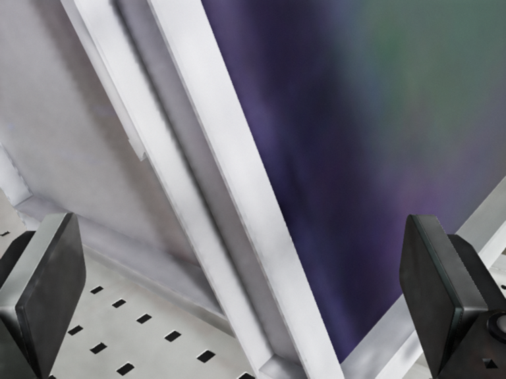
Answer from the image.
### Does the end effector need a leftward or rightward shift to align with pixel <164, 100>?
With respect to the fingers, pixel <164, 100> is located on the left.

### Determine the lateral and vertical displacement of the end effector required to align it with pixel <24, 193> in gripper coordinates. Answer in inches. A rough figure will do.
The in-plane displacement from the gripper axis to pixel <24, 193> amounts to 7 inches to the left and 5 inches down.

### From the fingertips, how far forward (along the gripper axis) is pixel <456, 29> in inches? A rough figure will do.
Counting only the direction the gripper points, pixel <456, 29> is ahead of the jaw tips by 5 inches.

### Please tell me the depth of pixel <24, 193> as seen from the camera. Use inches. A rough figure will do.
Pixel <24, 193> is at a depth of 17 inches.

